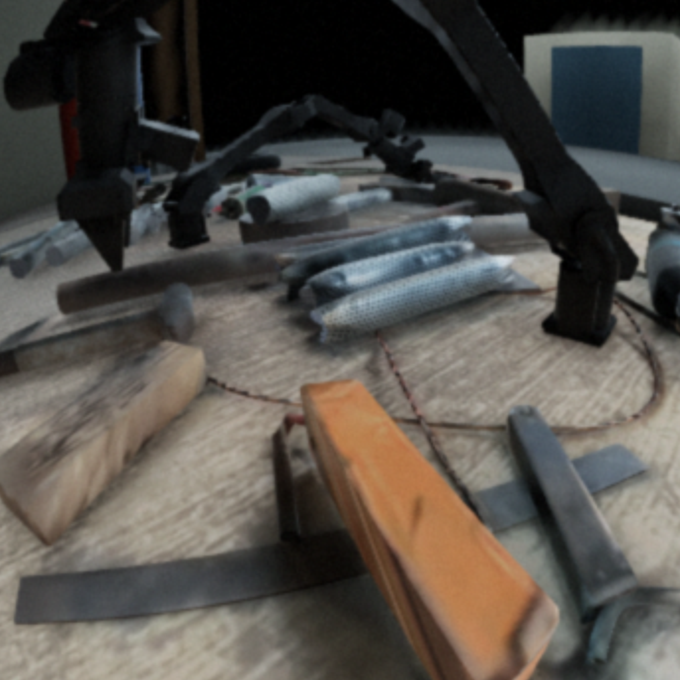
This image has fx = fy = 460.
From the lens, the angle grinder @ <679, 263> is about 38 cm away.
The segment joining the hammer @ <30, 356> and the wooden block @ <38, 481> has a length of 25 cm.
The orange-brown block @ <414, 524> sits 16 cm from the camera.
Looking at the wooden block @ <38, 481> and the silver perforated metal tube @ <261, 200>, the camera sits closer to the wooden block.
